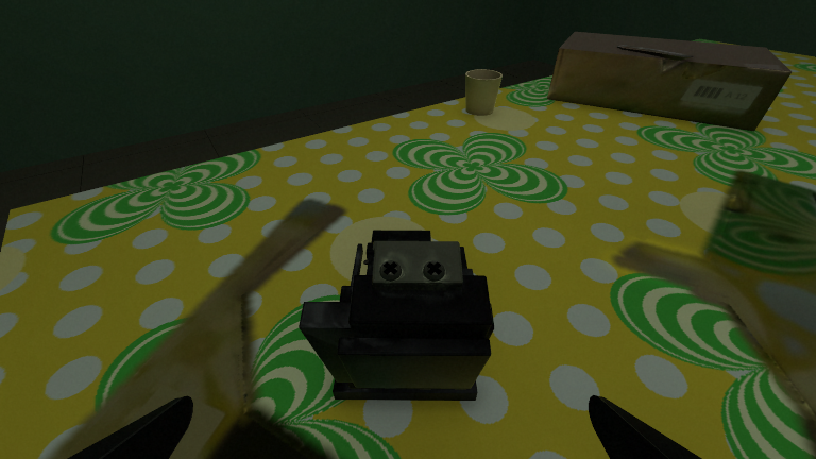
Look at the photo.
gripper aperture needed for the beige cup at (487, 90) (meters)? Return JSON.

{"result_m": 0.045}

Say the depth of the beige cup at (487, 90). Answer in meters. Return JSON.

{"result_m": 0.479}

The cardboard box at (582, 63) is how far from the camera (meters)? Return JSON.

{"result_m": 0.506}

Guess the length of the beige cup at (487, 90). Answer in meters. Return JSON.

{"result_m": 0.068}

